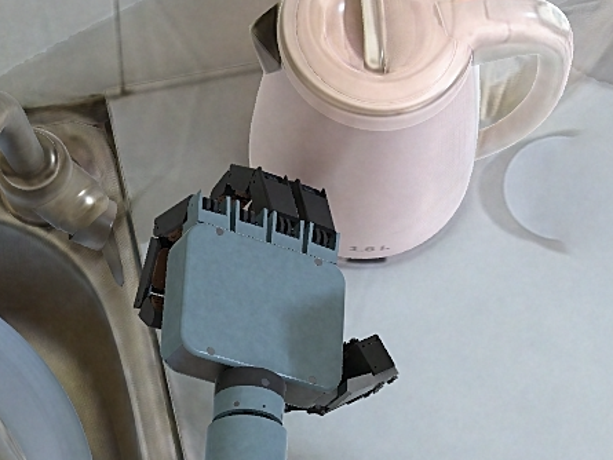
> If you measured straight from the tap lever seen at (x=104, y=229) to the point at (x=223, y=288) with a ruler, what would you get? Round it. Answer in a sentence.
A straight line from the tap lever seen at (x=104, y=229) to the point at (x=223, y=288) would be 0.2 m long.
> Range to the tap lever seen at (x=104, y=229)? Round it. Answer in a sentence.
Measured from the camera, the tap lever seen at (x=104, y=229) is 1.8 m away.
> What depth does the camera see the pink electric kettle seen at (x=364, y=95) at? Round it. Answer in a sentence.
The pink electric kettle seen at (x=364, y=95) sits 1.6 m from the camera.
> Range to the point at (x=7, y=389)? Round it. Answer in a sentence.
The range from the camera to the point at (x=7, y=389) is 1.8 m.
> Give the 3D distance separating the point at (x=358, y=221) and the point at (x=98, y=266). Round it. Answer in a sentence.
The 3D distance between the point at (x=358, y=221) and the point at (x=98, y=266) comes to 0.2 m.
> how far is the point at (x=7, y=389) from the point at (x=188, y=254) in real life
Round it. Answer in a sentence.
The point at (x=188, y=254) and the point at (x=7, y=389) sit about 0.3 m from each other.
